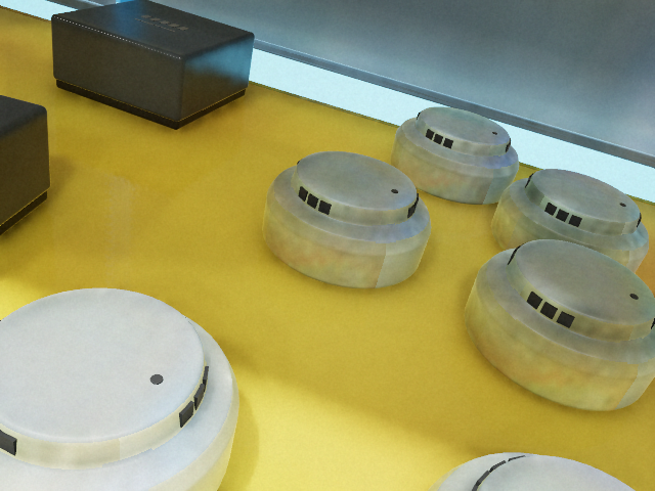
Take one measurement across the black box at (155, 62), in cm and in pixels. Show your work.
Real size ≈ 15.3 cm
Endpoints: (51, 30), (245, 90)
Apparent size = √((245 − 51)² + (90 − 30)²) = 203 px
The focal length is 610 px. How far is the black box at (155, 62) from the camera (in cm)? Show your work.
Depth = focal length × real size ÷ apparent size = 610 × 15.3 ÷ 203 = 46.0 cm
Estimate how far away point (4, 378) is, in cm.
18.0
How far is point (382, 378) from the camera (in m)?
0.276
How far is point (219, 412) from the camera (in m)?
0.201
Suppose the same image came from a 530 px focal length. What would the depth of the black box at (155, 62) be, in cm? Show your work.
Depth = focal length × real size ÷ apparent size = 530 × 15.3 ÷ 203 = 39.9 cm
